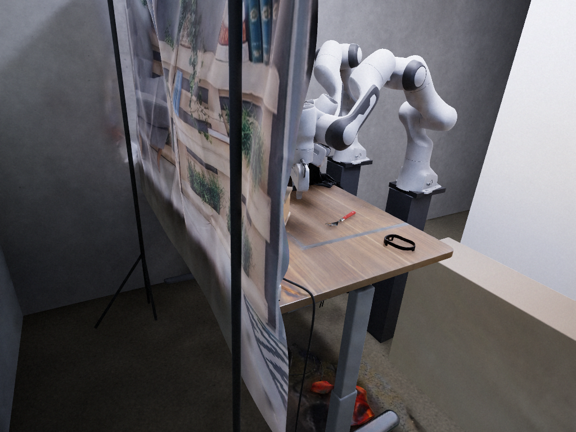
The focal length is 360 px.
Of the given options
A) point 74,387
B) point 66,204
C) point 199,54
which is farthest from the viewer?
point 66,204

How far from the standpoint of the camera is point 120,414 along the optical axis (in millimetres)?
1510

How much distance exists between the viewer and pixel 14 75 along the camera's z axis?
1.598m

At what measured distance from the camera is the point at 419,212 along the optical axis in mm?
1686

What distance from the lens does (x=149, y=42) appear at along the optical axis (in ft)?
4.708

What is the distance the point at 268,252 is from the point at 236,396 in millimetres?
489

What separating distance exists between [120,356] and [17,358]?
1.565 ft

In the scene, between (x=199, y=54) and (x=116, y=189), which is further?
(x=116, y=189)

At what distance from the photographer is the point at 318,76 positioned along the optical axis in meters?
1.515

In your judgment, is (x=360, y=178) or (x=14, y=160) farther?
(x=360, y=178)

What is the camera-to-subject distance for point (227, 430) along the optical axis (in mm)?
1472

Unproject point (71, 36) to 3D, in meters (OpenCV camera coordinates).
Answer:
(-1.001, -0.827, 1.643)

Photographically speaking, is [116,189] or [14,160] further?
[116,189]

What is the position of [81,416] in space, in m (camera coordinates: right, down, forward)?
(-0.866, 0.840, 1.491)

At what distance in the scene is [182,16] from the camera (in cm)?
94.0

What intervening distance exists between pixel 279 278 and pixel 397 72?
38.95 inches

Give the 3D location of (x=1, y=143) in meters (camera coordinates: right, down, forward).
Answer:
(-1.339, -0.340, 1.664)

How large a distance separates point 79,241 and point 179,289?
0.655 m

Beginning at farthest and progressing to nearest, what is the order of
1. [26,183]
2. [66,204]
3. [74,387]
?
[66,204]
[26,183]
[74,387]

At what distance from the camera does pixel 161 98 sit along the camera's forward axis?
1432mm

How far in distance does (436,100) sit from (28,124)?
1848 mm

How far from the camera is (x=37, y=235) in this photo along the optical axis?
188.3 cm

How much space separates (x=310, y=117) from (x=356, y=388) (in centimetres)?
126.4
